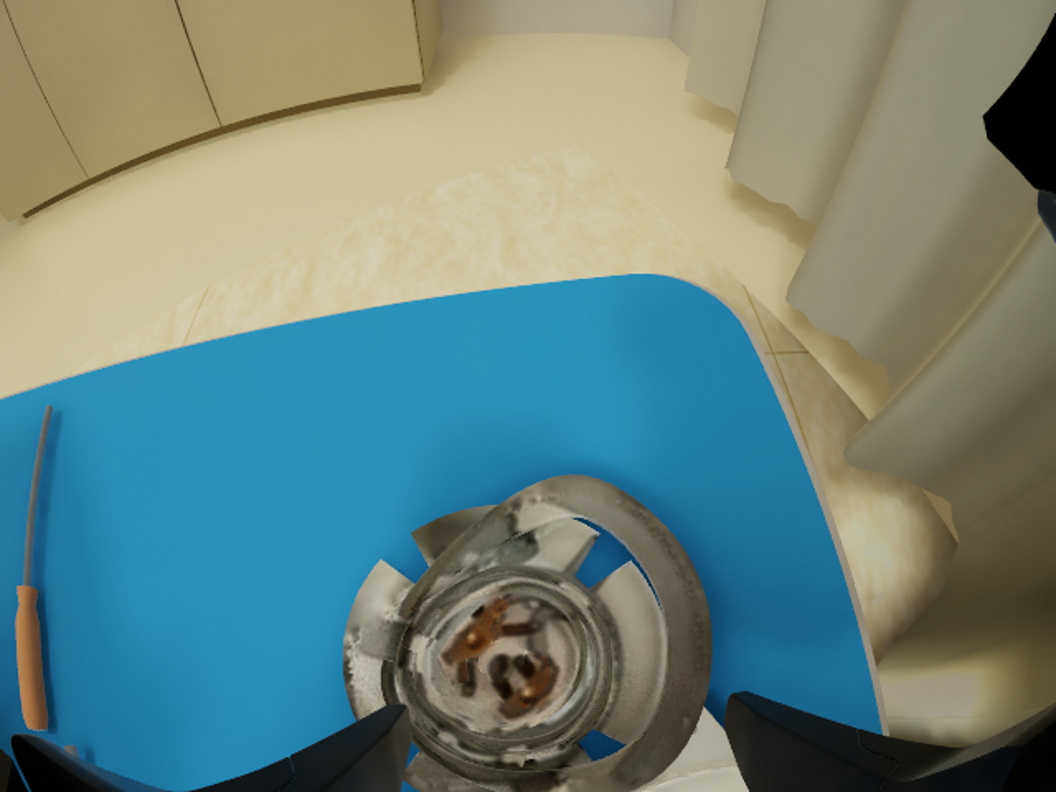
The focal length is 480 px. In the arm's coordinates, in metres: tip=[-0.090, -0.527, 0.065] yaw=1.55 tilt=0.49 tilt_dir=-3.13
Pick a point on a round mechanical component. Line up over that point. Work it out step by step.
Round mechanical component: pixel (507, 655)
Where the gripper would land: (563, 713)
Offset right in the picture ≈ -0.016 m
Offset up in the picture ≈ 0.018 m
Picture right, in the arm's axes = (cos(yaw), sin(yaw)) = (cos(1.55), sin(1.55)) = (0.021, 1.000)
Picture up, in the arm's axes = (-sin(yaw), cos(yaw)) = (-1.000, 0.021)
Move = offset right · picture right + offset up · picture up = -0.016 · (0.021, 1.000) + 0.018 · (-1.000, 0.021) = (-0.018, -0.016) m
Target = tip + move = (-0.090, -0.527) + (-0.018, -0.016) = (-0.108, -0.543) m
Distance to move = √((-0.018)² + (-0.016)²) = 0.024 m
Lined up before moving (within 0.02 m)? 0.024 ≥ 0.02, so no
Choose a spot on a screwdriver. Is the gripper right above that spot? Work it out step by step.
Screwdriver: pixel (28, 593)
Where the gripper would land: (563, 713)
Offset right in the picture ≈ -0.233 m
Offset up in the picture ≈ 0.001 m
Picture right, in the arm's axes = (cos(yaw), sin(yaw)) = (cos(1.55), sin(1.55)) = (0.021, 1.000)
Picture up, in the arm's axes = (-sin(yaw), cos(yaw)) = (-1.000, 0.021)
Move = offset right · picture right + offset up · picture up = -0.233 · (0.021, 1.000) + 0.001 · (-1.000, 0.021) = (-0.006, -0.233) m
Target = tip + move = (-0.090, -0.527) + (-0.006, -0.233) = (-0.096, -0.760) m
Distance to move = √((-0.006)² + (-0.233)²) = 0.233 m
Lined up (within 0.02 m)? 0.233 ≥ 0.02, so no
